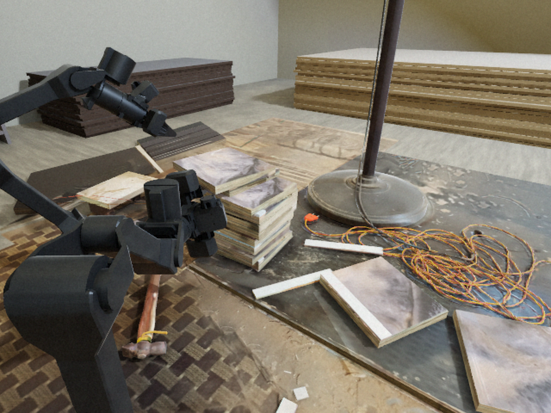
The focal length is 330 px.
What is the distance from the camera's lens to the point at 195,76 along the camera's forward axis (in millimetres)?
2413

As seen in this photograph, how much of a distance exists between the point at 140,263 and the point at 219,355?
0.983 ft

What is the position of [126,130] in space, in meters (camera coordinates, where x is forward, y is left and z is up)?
(2.045, 0.941, 0.480)

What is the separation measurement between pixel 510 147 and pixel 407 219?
127.7cm

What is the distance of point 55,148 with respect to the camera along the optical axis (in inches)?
67.60

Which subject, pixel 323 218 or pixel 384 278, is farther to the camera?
pixel 323 218

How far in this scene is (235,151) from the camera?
0.964 meters

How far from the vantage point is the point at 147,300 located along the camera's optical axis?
0.743 meters

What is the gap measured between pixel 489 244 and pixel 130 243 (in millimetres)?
1010

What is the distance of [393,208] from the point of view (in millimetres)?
1064

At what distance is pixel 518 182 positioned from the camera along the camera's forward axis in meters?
1.382

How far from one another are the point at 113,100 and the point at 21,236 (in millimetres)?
590

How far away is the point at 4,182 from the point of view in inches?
26.10

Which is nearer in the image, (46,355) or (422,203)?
(46,355)

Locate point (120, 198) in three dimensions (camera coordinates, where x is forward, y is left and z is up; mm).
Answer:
(1061, 506, 27)

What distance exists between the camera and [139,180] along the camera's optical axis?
3.909ft

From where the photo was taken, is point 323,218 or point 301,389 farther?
point 323,218

